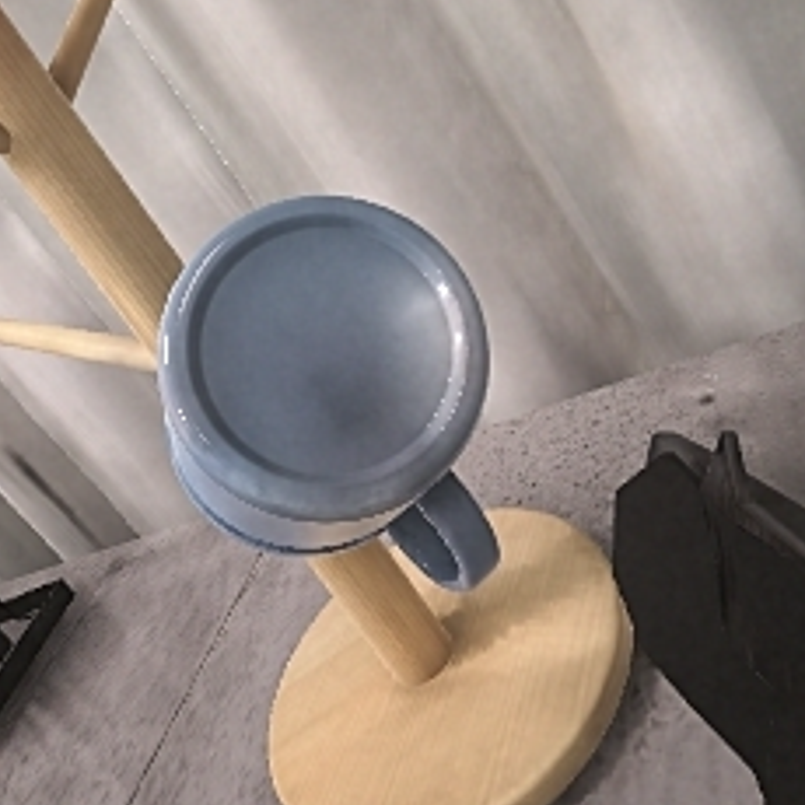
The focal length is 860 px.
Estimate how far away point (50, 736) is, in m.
0.418
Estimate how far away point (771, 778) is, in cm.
8.7
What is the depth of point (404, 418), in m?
0.159
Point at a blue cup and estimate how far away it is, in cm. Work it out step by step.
Position in the image: (267, 418)
Edge pixels: (164, 406), (486, 390)
Span in the image = sqrt((486 - 164)**2 + (406 - 390)**2) = 322 px
Actual span ~ 5.9 cm
Distance from the camera = focal length * actual span / span in the image = 860 * 5.9 / 322 = 15.8 cm
